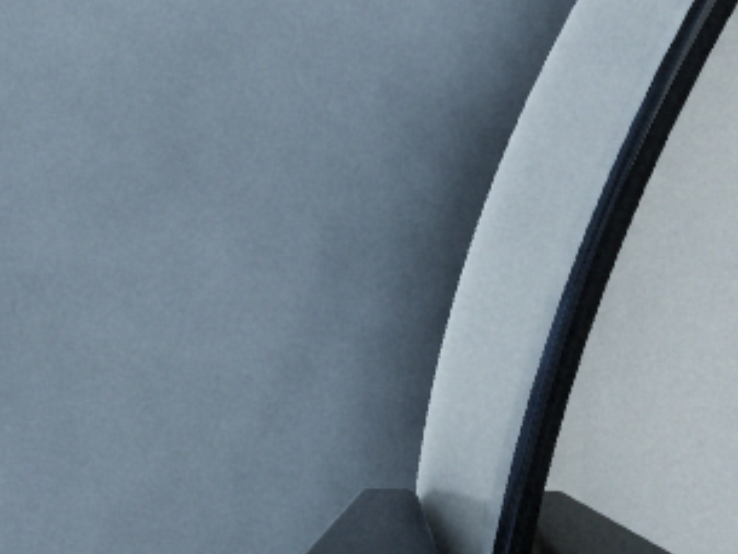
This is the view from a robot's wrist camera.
How far is the spot at pixel (601, 344) from me, looking through this camera, in inches? 5.1
Range to the spot at pixel (269, 206), in inches? 4.6
the camera and the spot at pixel (44, 547) less than 2 inches apart? No
What distance is there between the spot at pixel (543, 233) and the spot at pixel (44, 547), in inches? 2.0
